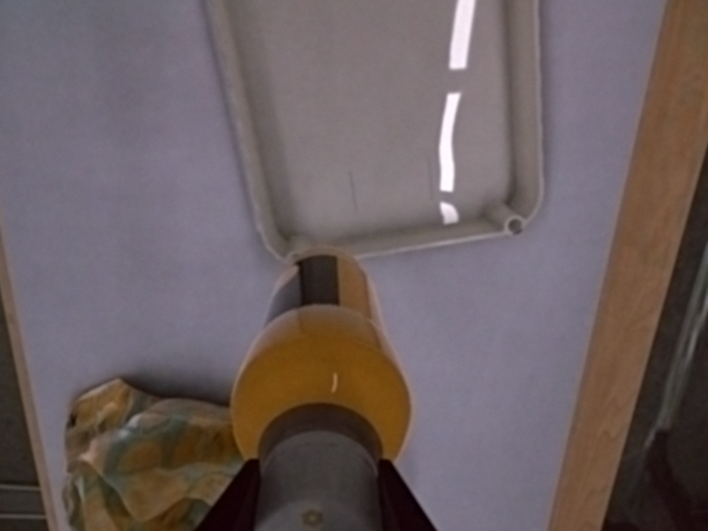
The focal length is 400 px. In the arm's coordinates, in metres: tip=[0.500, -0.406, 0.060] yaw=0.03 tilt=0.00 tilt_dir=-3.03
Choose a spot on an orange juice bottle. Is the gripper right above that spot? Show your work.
Orange juice bottle: at (323, 324)
Spot straight below the gripper: (324, 269)
Error right in the picture ≈ 0.001 m
Error up in the picture ≈ 0.025 m, ignoring height (the point only appears below the landing spot because of the viewpoint)
Picture right, in the arm's axes = (cos(yaw), sin(yaw)) = (cos(0.03), sin(0.03)) = (1.000, 0.030)
Picture up, in the arm's axes = (-sin(yaw), cos(yaw)) = (-0.030, 1.000)
Move = error right × picture right + error up × picture up = 0.001 × (1.000, 0.030) + 0.025 × (-0.030, 1.000) = (0.000, 0.025) m
Goal = tip + move = (0.500, -0.406) + (0.000, 0.025) = (0.500, -0.381) m
Length of the move = √(0.000² + 0.025²) = 0.025 m
Lined up (within 0.02 m)? 0.025 ≥ 0.02, so no
